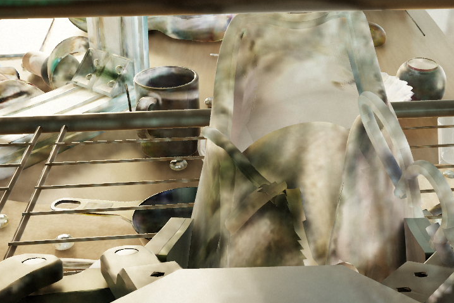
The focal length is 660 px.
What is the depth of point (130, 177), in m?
0.70
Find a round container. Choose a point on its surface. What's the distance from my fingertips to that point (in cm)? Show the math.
Where the fingertips would meet: pixel (300, 242), depth ~ 20.2 cm
Round container: pixel (427, 64), depth ~ 87.6 cm
Ahead = object depth - fingertip depth = 87.6 - 20.2 = 67.4 cm
Right of the fingertips ~ 15.1 cm
Down from the fingertips ~ -14.8 cm
Straight-line distance = sqrt(ahead**2 + right**2 + down**2) = sqrt(67.4**2 + 15.1**2 + (-14.8)**2) = 70.6 cm
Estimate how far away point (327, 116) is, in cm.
31.0
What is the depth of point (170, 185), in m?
0.69
